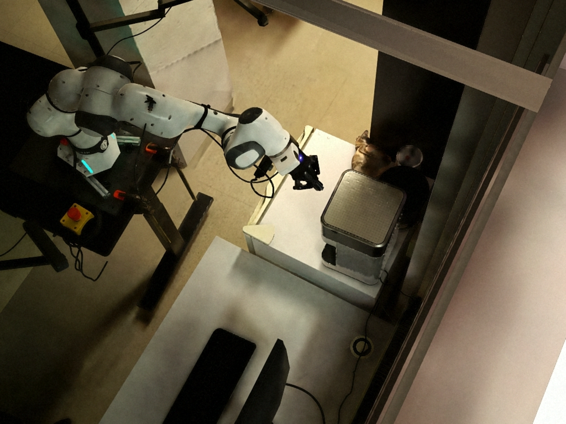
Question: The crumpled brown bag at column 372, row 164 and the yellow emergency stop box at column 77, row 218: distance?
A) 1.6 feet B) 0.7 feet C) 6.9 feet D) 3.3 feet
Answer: D

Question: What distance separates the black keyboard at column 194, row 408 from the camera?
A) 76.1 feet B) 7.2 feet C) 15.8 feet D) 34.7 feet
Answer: B

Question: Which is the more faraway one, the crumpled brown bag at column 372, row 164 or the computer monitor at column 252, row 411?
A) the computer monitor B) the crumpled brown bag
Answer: B

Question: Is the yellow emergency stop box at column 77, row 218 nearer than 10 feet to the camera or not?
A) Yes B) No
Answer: A

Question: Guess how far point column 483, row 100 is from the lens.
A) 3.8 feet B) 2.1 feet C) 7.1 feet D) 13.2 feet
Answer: A

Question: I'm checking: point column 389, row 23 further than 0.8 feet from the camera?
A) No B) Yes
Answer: B

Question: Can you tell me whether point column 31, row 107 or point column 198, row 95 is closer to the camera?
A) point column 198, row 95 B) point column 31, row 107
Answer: B

